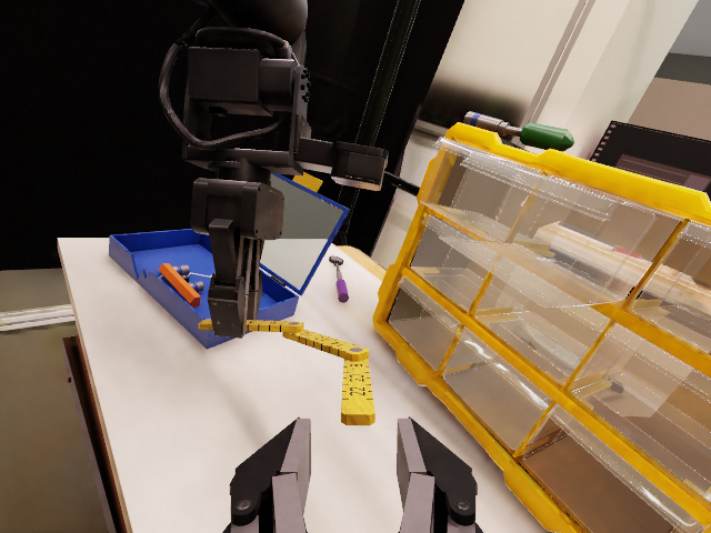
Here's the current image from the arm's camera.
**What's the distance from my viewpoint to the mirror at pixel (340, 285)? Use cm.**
The depth is 61.8cm.

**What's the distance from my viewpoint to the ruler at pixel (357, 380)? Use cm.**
The depth is 22.6cm.

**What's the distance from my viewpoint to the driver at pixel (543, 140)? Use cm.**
The depth is 39.2cm.

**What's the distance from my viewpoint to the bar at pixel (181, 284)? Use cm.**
The depth is 47.3cm.

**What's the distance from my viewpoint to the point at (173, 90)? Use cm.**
The depth is 135.7cm.

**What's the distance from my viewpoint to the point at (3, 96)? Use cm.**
The depth is 108.3cm.

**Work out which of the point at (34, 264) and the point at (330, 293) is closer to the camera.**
The point at (330, 293), I think.

